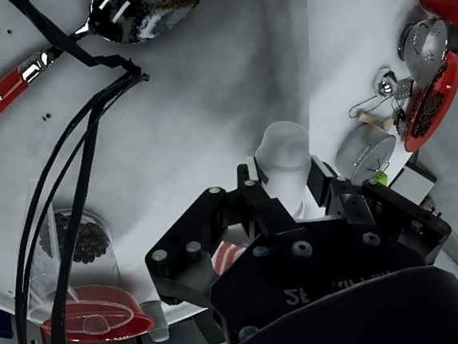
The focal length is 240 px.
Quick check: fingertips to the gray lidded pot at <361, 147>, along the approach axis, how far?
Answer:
9.2 cm
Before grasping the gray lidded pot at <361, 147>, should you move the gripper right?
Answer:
yes
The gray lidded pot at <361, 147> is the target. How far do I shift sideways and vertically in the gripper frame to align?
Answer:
right: 12.4 cm, down: 1.8 cm
